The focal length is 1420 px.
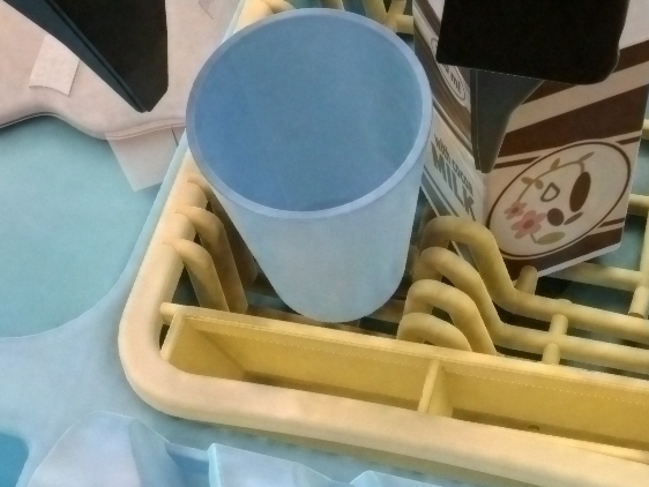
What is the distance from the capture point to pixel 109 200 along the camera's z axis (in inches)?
15.27

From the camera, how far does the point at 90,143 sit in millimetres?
400

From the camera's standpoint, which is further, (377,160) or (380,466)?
(377,160)

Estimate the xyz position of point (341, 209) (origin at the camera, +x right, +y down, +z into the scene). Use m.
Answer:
(0.003, -0.006, 0.267)

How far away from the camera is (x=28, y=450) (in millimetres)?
289

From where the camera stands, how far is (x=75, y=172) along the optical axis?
0.394m

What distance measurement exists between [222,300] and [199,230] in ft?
0.061

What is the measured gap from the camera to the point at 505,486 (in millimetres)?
289

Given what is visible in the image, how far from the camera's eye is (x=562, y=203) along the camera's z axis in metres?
0.331

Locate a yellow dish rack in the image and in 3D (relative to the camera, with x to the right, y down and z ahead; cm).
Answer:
(441, 426), at (2.2, 3.5, 27.2)

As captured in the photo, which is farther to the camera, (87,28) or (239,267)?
(239,267)

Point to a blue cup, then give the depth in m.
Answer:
(307, 155), 0.326 m

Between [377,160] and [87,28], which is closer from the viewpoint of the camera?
[87,28]

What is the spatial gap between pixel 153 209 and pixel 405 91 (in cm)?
6.8

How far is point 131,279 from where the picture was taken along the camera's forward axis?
306 millimetres

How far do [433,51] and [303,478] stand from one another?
10.6 centimetres

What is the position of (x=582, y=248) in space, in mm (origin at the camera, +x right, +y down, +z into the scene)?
(63, 1, 350)

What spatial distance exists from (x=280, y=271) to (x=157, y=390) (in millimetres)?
40

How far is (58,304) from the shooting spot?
1.211ft
